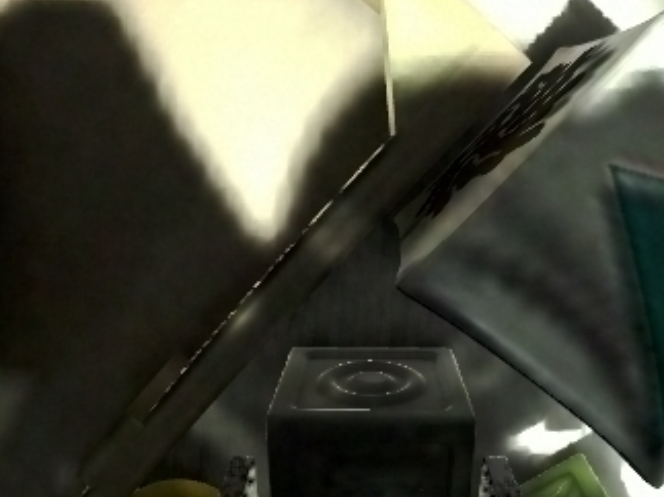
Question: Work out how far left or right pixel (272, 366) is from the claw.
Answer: Left 33 mm.

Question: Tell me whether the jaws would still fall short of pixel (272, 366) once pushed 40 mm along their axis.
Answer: No.

